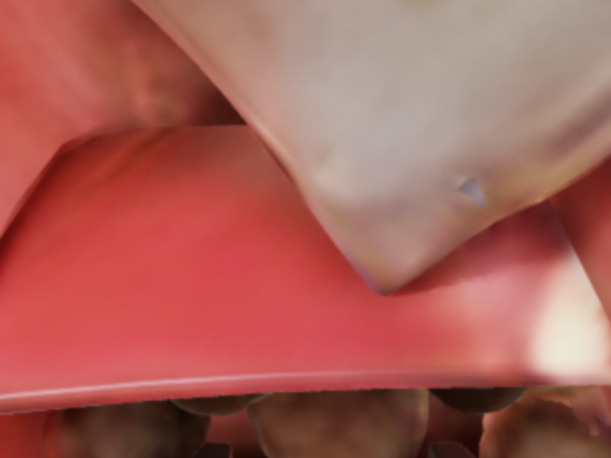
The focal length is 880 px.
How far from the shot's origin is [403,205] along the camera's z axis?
0.083m

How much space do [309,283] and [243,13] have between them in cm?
2.9

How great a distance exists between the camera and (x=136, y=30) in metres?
0.106

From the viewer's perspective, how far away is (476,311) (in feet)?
0.292

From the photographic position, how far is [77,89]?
10.9cm

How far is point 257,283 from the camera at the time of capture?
0.092m

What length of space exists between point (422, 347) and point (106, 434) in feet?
0.187

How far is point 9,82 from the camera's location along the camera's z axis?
103 mm

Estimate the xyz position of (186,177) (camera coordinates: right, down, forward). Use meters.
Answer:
(-0.014, -0.006, 0.107)

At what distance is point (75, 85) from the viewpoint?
109 millimetres

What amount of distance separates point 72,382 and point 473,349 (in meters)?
0.038

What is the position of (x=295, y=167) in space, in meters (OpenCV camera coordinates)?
(-0.001, -0.006, 0.085)

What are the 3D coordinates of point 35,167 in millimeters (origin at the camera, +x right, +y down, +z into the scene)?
(-32, -7, 103)

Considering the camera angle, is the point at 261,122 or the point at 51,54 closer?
the point at 261,122

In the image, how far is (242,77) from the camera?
0.082 m

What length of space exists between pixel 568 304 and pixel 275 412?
1.97 inches

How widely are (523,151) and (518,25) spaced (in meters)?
0.013

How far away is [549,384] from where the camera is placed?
8.4 centimetres

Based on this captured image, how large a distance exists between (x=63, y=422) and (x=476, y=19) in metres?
0.085
